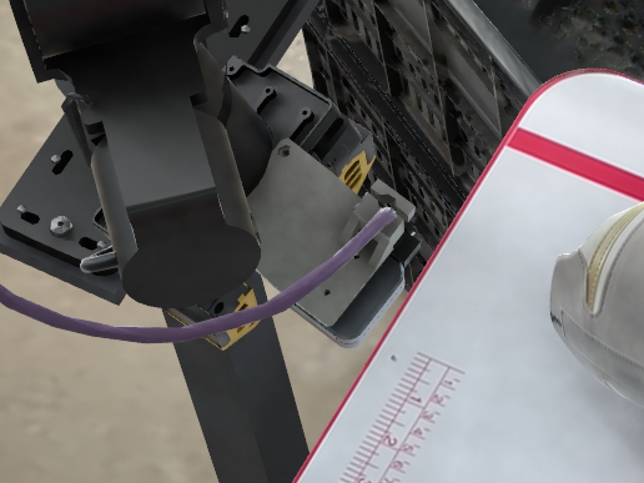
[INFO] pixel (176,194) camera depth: 1.2 metres
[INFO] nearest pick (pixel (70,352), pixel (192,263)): pixel (192,263)
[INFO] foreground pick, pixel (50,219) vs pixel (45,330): pixel (50,219)
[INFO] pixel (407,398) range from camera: 1.6 metres
